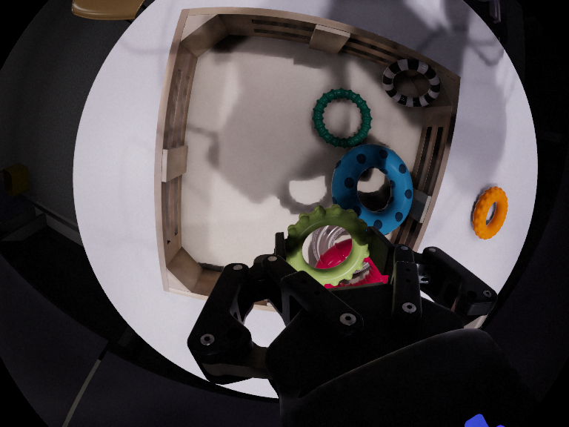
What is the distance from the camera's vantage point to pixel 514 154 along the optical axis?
216 mm

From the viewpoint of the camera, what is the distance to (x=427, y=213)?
19.3cm

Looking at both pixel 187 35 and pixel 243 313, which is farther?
pixel 187 35

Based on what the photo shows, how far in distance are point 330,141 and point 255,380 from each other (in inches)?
19.13

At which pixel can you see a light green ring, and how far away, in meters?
(328, 213), 0.145 meters

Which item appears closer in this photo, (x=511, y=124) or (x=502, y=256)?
(x=511, y=124)

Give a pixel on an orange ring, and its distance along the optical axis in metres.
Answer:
(500, 210), 0.232 metres

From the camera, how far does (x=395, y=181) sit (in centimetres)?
20.5

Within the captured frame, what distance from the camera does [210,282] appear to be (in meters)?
0.244

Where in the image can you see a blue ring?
(396, 207)

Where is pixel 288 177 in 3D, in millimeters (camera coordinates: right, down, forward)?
(4, -38, 227)

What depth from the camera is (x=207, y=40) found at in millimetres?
156

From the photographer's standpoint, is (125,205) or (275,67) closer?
(275,67)

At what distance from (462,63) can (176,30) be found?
34.0 cm

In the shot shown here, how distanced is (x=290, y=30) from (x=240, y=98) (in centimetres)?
8.5

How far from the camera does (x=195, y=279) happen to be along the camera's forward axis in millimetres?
239

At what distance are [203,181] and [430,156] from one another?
0.247 metres

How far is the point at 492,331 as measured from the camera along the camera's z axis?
661mm

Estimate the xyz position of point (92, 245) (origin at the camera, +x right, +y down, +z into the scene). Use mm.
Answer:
(-310, 51, 257)

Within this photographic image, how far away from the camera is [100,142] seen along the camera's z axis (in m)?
0.205

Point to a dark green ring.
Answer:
(323, 133)
